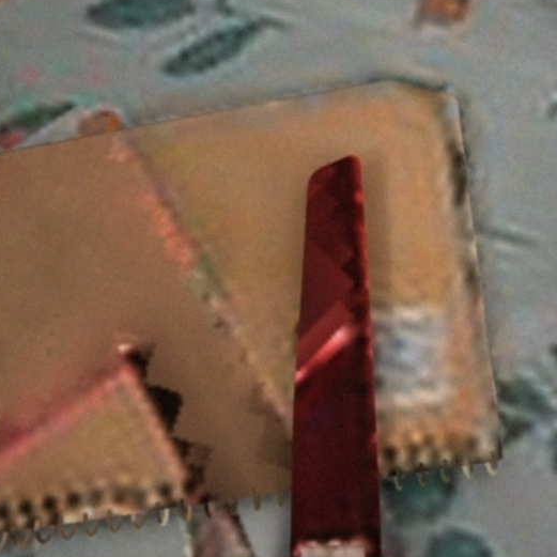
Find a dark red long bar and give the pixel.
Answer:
(333, 373)

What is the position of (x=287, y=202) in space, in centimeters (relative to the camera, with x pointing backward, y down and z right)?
(-20.6, -3.0, 0.4)

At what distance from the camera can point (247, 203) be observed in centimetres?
20.7

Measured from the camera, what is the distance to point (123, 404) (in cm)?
19.9

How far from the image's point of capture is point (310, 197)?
0.610ft

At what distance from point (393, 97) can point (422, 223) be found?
0.171 ft

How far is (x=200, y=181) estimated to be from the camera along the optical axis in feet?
0.688

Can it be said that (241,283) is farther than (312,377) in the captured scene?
Yes

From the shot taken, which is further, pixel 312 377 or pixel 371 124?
pixel 371 124

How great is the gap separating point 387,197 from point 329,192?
1.18 inches

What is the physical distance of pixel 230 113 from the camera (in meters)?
0.213

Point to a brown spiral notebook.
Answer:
[128, 329]

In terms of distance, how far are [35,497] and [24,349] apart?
0.056m

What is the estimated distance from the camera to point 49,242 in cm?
21.1

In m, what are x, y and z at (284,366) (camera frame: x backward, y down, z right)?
(-0.196, 0.033, 0.003)

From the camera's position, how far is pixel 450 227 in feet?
0.653

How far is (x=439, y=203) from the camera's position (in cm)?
20.1

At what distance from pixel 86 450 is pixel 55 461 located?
0.040 ft

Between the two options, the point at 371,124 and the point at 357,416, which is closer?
the point at 357,416
